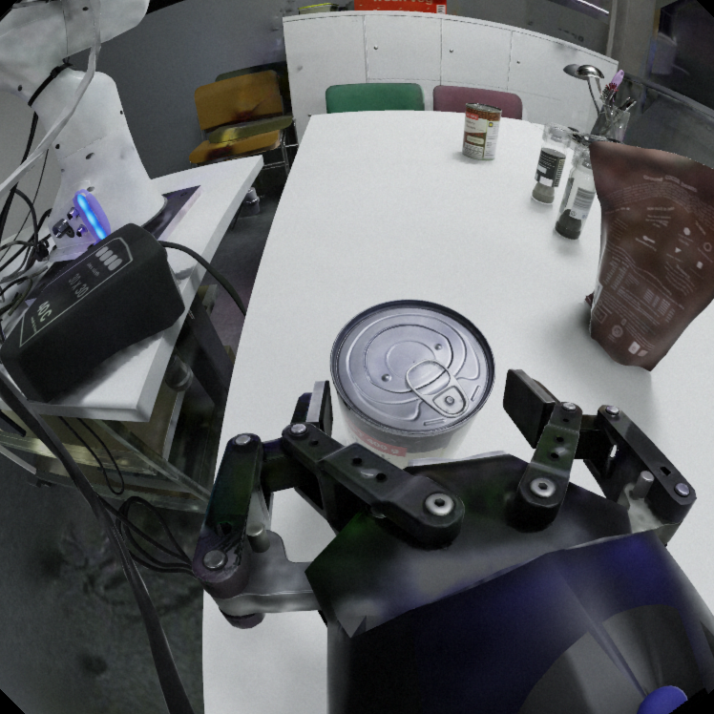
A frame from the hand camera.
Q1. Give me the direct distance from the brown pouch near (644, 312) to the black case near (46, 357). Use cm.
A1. About 54.1 cm.

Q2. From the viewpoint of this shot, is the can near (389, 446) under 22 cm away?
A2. Yes.

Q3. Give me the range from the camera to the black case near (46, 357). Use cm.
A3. About 21.4 cm.

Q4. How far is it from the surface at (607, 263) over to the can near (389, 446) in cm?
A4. About 27.9 cm.

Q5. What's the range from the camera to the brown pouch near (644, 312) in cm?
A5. About 22.5 cm.

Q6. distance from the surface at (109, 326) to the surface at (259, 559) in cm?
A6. About 27.3 cm.

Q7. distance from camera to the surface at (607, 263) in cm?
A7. About 25.1 cm.

